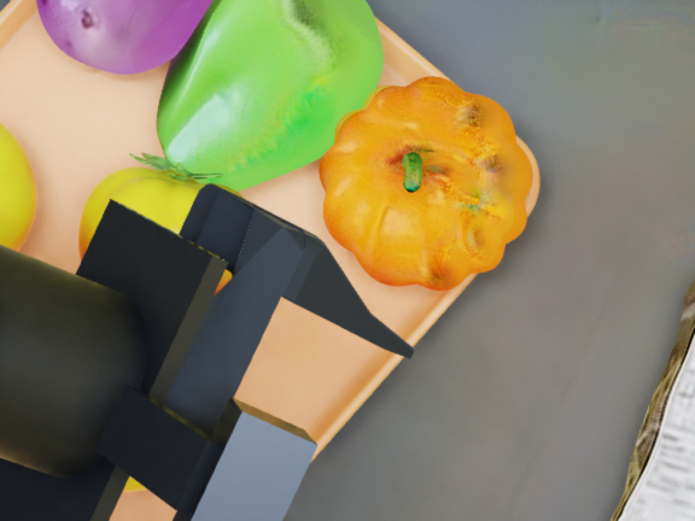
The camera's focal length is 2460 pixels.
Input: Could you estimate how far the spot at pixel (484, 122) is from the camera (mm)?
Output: ~960 mm
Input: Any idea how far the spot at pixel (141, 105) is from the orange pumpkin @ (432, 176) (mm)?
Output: ~143 mm
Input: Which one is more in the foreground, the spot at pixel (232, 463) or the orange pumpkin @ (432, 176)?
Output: The spot at pixel (232, 463)
